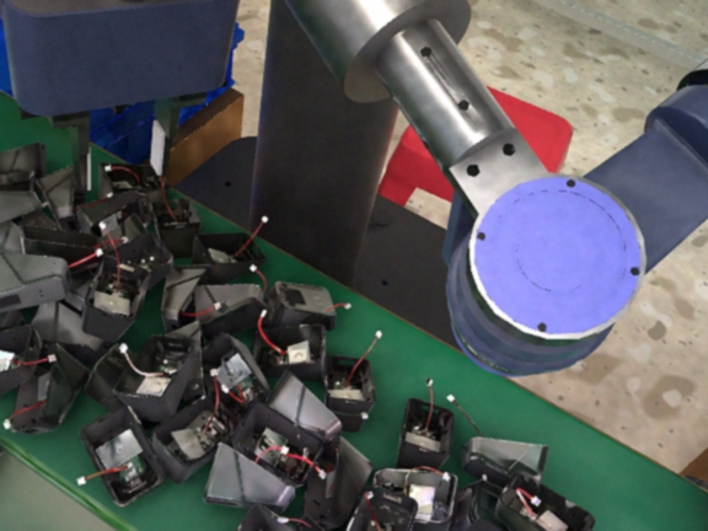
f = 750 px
Estimate the distance between the camera and the surface at column 302, row 456. Answer in centimetres.

About 58.8 centimeters.

Depth ordering question: the surface at column 701, row 338 in front of the dark grey housing at column 256, row 483 relative to the camera? (Y/N)

N

How far apart, point to point, are the dark grey housing at column 256, row 483 and the surface at column 302, row 456, in centimetres?

approx 5.7 centimeters

Does the camera see the surface at column 207, row 146 at a greater distance than the surface at column 462, row 171? (Y/N)

Y

